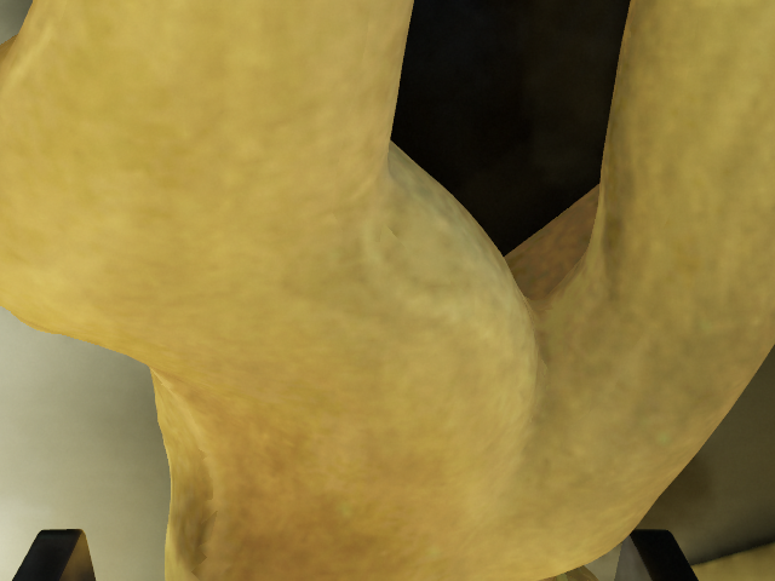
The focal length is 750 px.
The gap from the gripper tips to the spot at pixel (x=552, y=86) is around 8.0 centimeters.
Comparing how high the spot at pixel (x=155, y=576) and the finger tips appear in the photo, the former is lower.
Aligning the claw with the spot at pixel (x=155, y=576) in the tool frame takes 5.6 centimeters left and 7.4 centimeters down.
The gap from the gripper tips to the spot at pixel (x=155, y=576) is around 10.7 centimeters.
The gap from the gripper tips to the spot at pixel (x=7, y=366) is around 8.2 centimeters.
